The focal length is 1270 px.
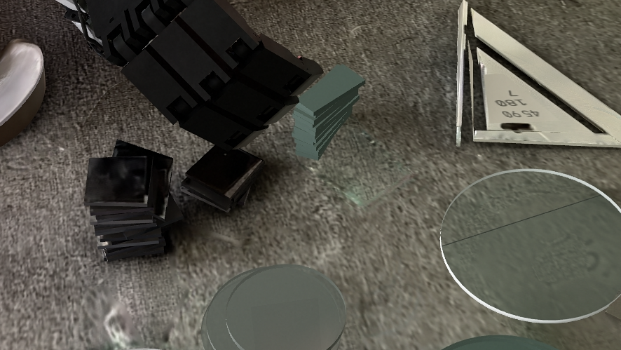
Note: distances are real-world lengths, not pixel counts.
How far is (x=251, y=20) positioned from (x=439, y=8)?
195mm

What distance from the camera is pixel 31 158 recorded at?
1.185 m

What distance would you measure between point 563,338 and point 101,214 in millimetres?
396

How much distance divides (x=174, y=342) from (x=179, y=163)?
0.654ft

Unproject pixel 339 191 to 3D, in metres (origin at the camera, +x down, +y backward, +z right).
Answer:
(0.015, -1.157, 0.026)

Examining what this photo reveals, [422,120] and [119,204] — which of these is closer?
[119,204]

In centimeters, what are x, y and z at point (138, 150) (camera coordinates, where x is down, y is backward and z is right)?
(-2.1, -110.1, -14.9)

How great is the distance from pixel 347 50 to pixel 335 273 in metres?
0.282

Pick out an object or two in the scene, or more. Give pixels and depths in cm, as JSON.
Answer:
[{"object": "large round glass disc", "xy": [558, 223], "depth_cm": 112.5}, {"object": "triangular speed square", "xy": [542, 125], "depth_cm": 119.8}, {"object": "small glass disc", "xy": [301, 314], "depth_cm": 104.6}]

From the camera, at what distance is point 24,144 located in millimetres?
1197

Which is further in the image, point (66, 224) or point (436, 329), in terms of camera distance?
point (66, 224)

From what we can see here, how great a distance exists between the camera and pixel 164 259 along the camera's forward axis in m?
1.105

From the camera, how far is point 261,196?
1154 millimetres

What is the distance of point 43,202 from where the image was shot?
1150 mm

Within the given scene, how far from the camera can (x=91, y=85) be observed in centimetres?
125.0

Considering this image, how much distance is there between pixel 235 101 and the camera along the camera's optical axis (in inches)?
38.99

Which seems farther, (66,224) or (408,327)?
(66,224)

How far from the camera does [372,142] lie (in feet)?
3.929
